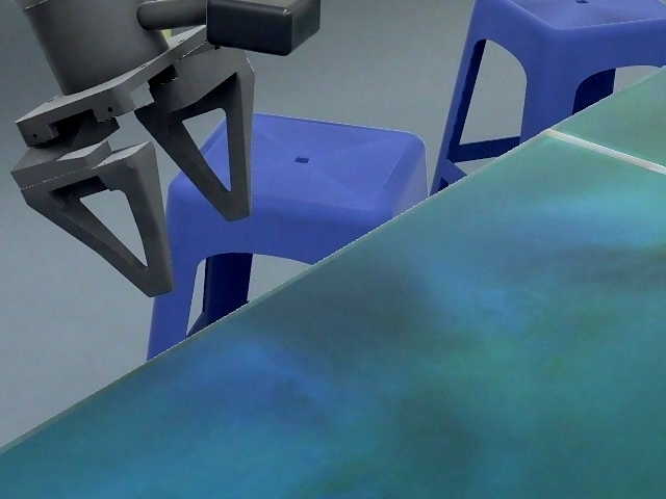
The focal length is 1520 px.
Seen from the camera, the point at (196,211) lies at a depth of 175 centimetres.
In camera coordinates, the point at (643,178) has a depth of 111 centimetres.
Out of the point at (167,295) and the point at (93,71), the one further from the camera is the point at (167,295).
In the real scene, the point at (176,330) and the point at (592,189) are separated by 83 centimetres, point to point.
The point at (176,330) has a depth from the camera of 181 centimetres.
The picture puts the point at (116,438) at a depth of 79 centimetres.
